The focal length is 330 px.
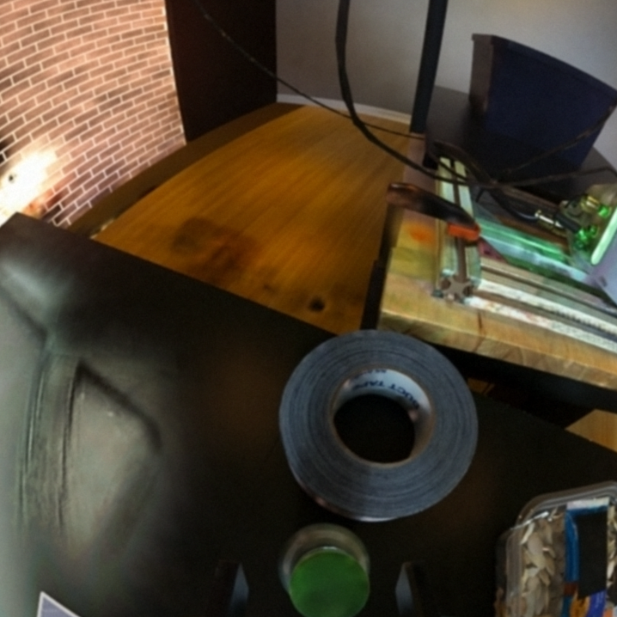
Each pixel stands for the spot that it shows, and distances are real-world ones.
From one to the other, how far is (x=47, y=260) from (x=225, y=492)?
0.499m

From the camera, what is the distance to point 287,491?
9.17 inches

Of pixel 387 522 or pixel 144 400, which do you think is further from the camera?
pixel 144 400

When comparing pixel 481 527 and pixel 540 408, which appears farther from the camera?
pixel 540 408

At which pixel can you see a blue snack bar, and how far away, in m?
(590, 587), 0.097 m

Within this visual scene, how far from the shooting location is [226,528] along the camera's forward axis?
0.693 ft

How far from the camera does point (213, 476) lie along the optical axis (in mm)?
240

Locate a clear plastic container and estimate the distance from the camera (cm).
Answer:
(499, 587), 15.6 cm

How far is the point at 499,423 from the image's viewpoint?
26.2 centimetres

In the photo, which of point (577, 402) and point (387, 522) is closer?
point (387, 522)

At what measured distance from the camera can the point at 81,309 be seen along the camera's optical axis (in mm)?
362

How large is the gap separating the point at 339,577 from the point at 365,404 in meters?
0.213

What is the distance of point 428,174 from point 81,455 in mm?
422

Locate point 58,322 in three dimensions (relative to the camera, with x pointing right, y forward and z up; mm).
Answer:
(-337, 350, -9)

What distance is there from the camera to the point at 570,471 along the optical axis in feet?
0.725

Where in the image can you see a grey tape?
(302, 403)

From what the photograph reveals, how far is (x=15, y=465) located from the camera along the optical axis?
0.226 m

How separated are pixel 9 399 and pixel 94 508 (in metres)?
0.207

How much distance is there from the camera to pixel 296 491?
0.232m

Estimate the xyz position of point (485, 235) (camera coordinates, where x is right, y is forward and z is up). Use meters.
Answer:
(0.190, 0.312, 0.084)
